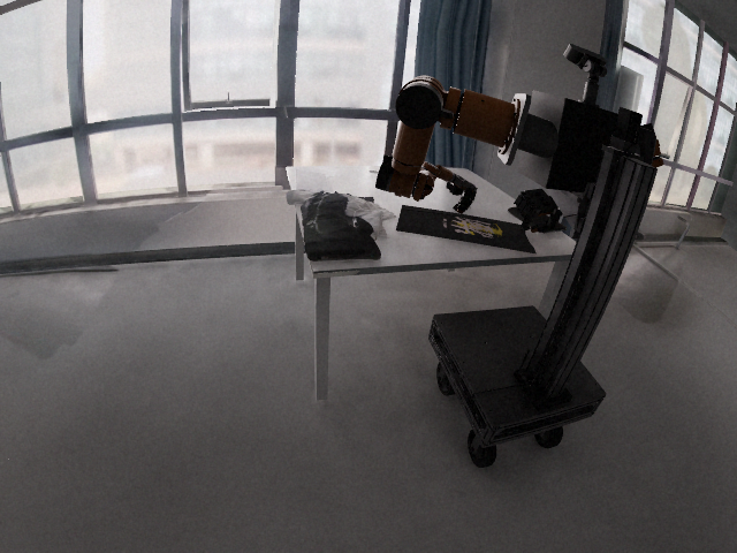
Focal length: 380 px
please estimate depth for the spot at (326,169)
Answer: 2142 mm
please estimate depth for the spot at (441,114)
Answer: 911 mm
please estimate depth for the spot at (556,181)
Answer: 968 mm
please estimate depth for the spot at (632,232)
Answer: 869 mm
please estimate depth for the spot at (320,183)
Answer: 1903 mm
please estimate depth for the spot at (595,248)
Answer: 944 mm
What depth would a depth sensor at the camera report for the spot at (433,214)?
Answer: 1649 mm
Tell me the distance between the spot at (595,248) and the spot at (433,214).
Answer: 814 mm
